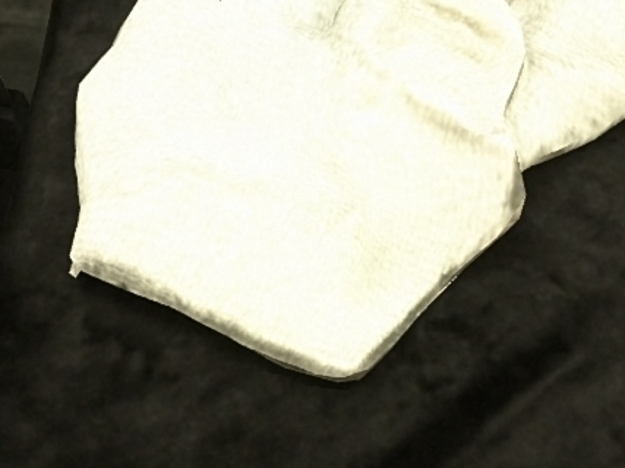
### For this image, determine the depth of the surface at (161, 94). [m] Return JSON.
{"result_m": 0.410}

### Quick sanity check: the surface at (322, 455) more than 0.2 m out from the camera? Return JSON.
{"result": true}

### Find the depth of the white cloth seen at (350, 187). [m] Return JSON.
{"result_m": 0.380}

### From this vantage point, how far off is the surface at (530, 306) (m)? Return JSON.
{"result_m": 0.402}

